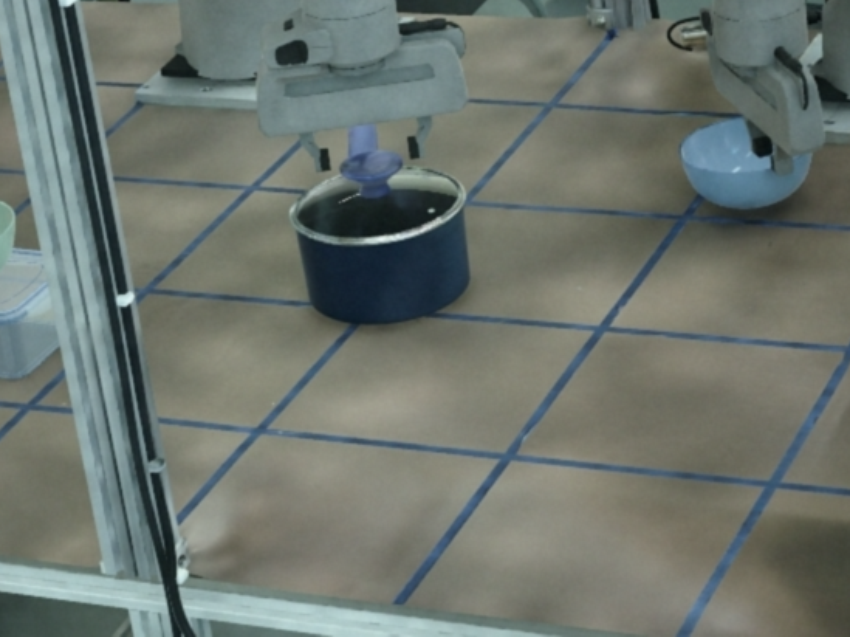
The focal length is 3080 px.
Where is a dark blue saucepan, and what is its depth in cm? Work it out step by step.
Position in the image: (358, 295)
Endpoints: (305, 282), (468, 259)
Span in pixels = sqrt((468 - 305)^2 + (282 - 259)^2) = 165 px
Actual span ≈ 15.9 cm
Depth = focal length * actual span / span in pixels = 3080 * 15.9 / 165 = 296.8 cm
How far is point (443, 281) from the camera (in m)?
2.949
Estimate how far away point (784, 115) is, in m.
2.892
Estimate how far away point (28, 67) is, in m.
2.393
